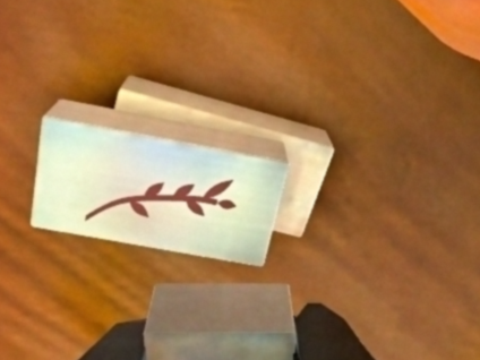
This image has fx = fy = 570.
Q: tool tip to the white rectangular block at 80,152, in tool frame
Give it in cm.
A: left: 3.5 centimetres, then up: 3.9 centimetres, then forward: 2.1 centimetres
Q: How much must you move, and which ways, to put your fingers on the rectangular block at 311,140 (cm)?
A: right: 2.4 centimetres, then up: 3.8 centimetres, then forward: 3.8 centimetres
